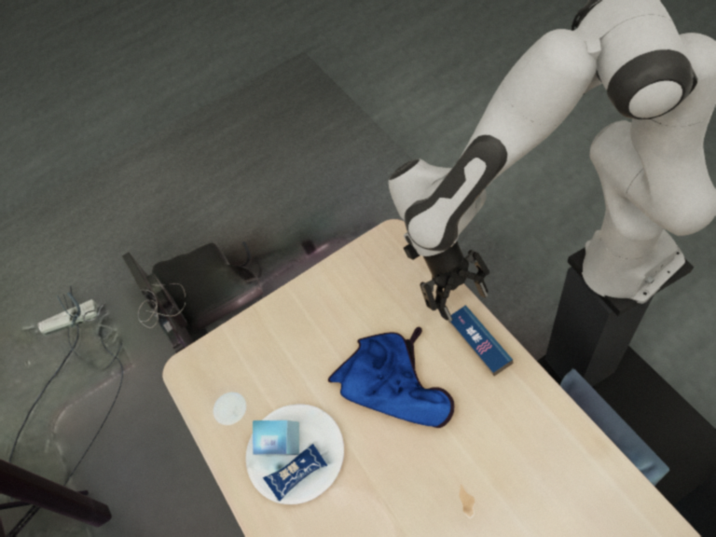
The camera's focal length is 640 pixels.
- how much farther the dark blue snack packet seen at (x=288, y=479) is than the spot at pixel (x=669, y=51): 0.46m.
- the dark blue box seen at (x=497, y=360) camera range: 1.35m.
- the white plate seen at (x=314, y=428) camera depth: 1.35m.
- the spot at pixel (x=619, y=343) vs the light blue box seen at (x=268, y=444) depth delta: 0.37m.
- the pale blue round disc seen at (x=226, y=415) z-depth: 1.40m.
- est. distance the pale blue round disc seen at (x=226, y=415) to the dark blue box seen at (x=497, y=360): 0.60m.
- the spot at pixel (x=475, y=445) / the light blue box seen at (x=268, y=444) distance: 0.42m.
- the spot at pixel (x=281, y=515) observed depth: 1.27m.
